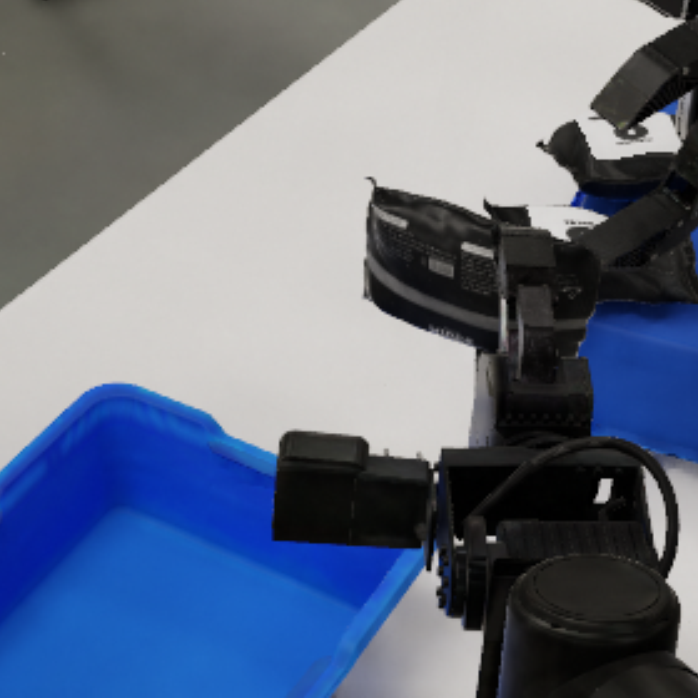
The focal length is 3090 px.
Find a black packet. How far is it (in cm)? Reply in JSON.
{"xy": [437, 292], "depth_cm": 161.8}
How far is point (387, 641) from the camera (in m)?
1.803
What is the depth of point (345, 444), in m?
1.449
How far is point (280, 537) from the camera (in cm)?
145.2
